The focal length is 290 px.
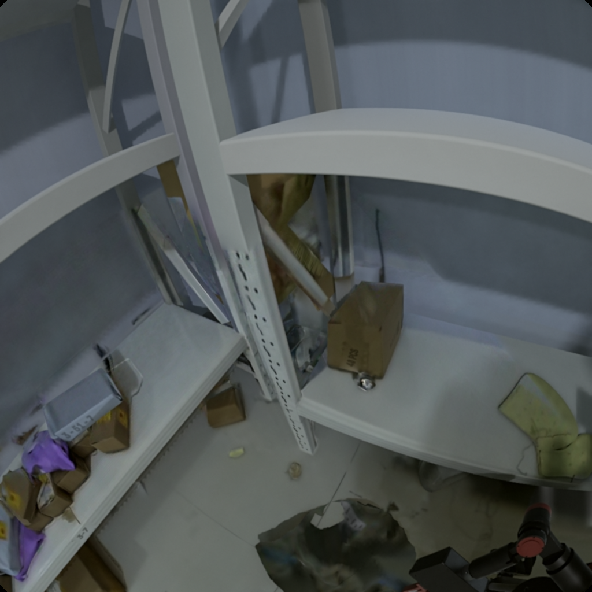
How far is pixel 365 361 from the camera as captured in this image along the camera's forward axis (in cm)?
64.2

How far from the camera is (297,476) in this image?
78.0 cm

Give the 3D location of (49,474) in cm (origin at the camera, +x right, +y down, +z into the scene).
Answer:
(-61.0, 44.2, 41.6)

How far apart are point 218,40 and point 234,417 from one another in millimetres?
1033

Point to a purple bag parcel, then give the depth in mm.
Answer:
(39, 457), 416 mm

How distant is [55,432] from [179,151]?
2.313ft

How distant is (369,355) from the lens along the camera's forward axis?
0.64m

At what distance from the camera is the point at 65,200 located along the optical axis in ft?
1.04

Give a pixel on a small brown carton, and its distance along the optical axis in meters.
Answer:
(229, 408), 0.962 meters

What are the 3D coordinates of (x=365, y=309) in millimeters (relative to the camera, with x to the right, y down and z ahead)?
(163, 30, 653)

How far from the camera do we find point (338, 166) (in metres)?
0.24

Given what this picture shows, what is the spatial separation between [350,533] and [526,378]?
0.63m

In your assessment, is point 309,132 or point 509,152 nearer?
point 509,152

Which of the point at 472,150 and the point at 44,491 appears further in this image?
the point at 44,491

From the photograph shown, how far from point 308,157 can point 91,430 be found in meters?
0.74

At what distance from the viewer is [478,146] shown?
16.5cm

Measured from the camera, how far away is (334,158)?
0.770 ft

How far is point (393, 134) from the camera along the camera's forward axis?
195mm

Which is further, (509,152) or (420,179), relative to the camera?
(420,179)
